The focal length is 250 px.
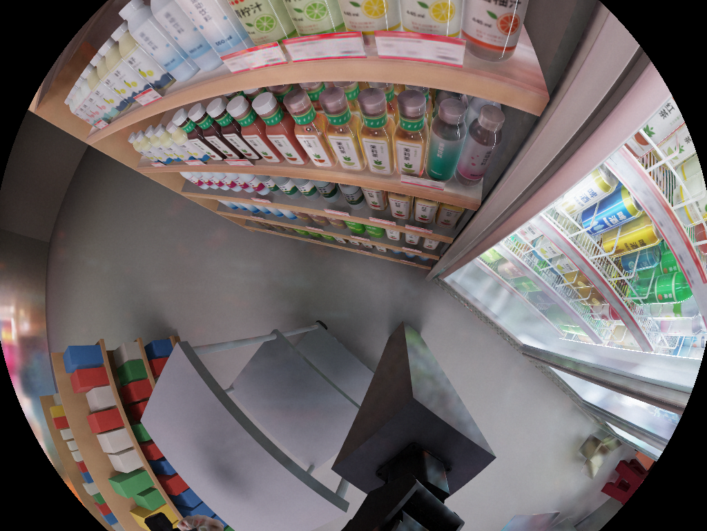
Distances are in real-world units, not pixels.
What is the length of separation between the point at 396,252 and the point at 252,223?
1.03m

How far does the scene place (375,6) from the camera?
0.15 meters

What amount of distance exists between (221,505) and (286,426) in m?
0.50

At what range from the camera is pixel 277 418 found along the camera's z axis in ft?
2.92

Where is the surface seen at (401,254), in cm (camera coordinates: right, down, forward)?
(27.8, -6.2, 142.4)

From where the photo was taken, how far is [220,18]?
16.2cm

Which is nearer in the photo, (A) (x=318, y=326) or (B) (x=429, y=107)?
(B) (x=429, y=107)

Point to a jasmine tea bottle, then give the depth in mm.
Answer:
(375,117), 338 mm

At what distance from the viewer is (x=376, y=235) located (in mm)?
1082

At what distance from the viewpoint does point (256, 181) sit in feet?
2.70

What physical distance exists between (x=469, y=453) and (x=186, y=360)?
0.58 m

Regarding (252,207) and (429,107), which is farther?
(252,207)

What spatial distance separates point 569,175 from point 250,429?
67.8 centimetres

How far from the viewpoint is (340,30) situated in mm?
200

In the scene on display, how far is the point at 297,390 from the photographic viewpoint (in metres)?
0.90

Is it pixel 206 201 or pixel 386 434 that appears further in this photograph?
pixel 206 201

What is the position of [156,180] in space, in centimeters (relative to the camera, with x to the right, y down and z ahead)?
(-94.6, -40.9, 88.2)

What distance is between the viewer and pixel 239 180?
83.5cm
